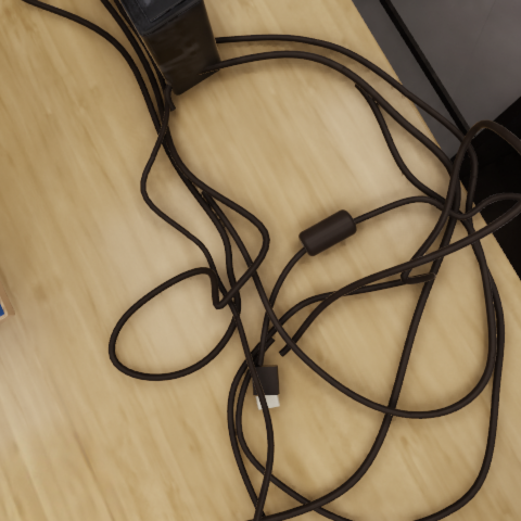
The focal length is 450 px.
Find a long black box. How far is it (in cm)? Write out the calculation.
Pixel: (164, 26)
Edge pixels: (147, 49), (207, 14)
Apparent size = √((207 − 147)² + (49 − 14)²) = 69 px
Real size ≈ 3.5 cm
Depth = focal length × real size / apparent size = 450 × 3.5 / 69 = 22.8 cm
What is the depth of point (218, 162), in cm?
27.3
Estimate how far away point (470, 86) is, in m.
0.473
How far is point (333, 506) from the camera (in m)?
0.245
